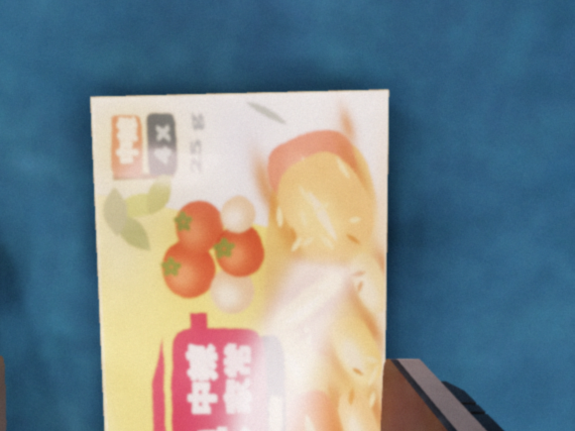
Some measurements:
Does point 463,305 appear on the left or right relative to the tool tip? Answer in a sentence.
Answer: In the photo, point 463,305 is found to the right of the gripper.
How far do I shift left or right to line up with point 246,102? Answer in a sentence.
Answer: Relative to the jaws, the side-to-side position of point 246,102 is 1.3 centimetres right.
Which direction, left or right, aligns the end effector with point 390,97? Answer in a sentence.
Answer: Relative to my fingers, point 390,97 is on my right.
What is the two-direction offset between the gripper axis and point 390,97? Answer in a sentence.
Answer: The alignment correction needed for point 390,97 in the tool frame is 5.5 centimetres right and 6.8 centimetres up.
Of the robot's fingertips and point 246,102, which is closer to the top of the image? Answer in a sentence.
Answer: Point 246,102 is nearer the top of the image than the robot's fingertips.
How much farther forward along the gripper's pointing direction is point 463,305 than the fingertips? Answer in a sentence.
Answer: The gripper's remaining advance to be level with point 463,305 is 3.7 centimetres.
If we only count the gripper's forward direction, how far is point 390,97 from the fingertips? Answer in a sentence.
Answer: Depth-wise, along the approach, point 390,97 lies in front of the fingers by 3.8 centimetres.
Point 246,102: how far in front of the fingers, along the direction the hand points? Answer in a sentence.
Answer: To be level with point 246,102, the gripper must still advance 1.5 centimetres.
